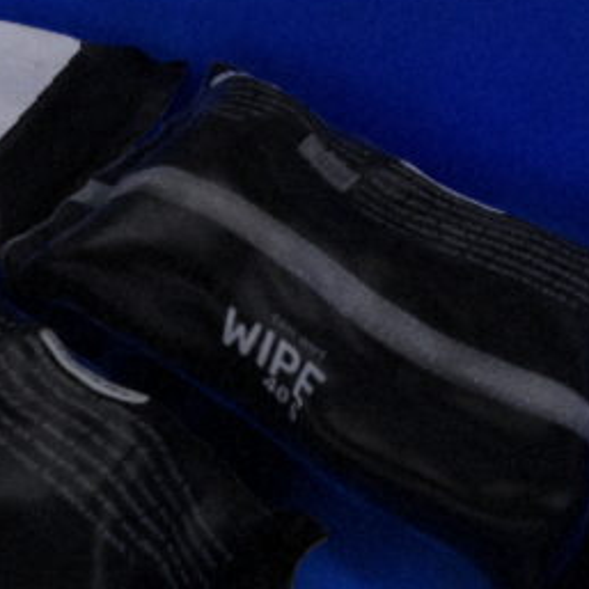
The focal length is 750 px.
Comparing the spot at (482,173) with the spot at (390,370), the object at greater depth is the spot at (482,173).
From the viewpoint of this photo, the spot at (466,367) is 13.6 centimeters away.
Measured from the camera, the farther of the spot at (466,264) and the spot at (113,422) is the spot at (466,264).
